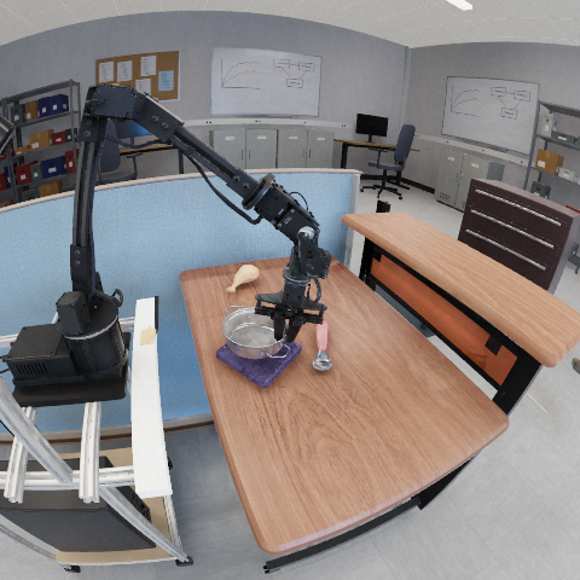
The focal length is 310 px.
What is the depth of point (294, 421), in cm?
37.8
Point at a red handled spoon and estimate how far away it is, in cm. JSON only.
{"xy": [325, 364], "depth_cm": 46.8}
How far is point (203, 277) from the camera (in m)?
0.694
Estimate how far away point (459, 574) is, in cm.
52.8
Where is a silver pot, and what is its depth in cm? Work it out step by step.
Location: (244, 334)
Endpoints: (222, 332), (287, 332)
Size in pixels = 287 - 222 = 65 px
Real size ~ 9.7 cm
Distance = focal length * real size / size in pixels = 310 * 9.7 / 65 = 46.3 cm
